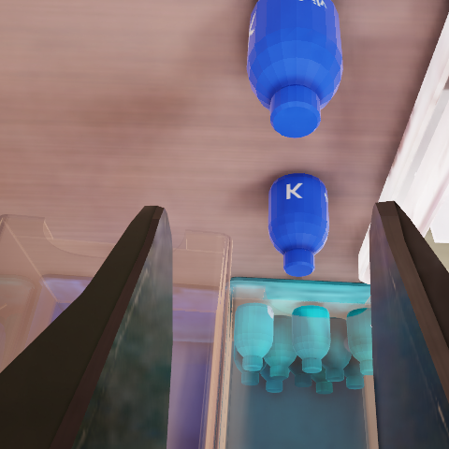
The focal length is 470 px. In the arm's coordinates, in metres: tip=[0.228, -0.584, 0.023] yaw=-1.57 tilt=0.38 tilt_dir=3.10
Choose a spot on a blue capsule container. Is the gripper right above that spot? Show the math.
Blue capsule container: at (310, 223)
Where the gripper would land: (276, 113)
Gap right in the picture ≈ 0.014 m
Gap up in the picture ≈ -0.066 m
Picture right, in the arm's axes = (cos(yaw), sin(yaw)) = (cos(-1.57), sin(-1.57)) = (0.001, -1.000)
Picture up, in the arm's axes = (-sin(yaw), cos(yaw)) = (1.000, 0.001)
Move = gap right × picture right + gap up × picture up = 0.014 × (0.001, -1.000) + (-0.066) × (1.000, 0.001) = (-0.066, -0.014) m
New position = tip + move = (0.228, -0.584) + (-0.066, -0.014) = (0.162, -0.598) m
Length of the move = √((-0.066)² + (-0.014)²) = 0.067 m
Lined up (within 0.02 m)? 0.067 ≥ 0.02, so no
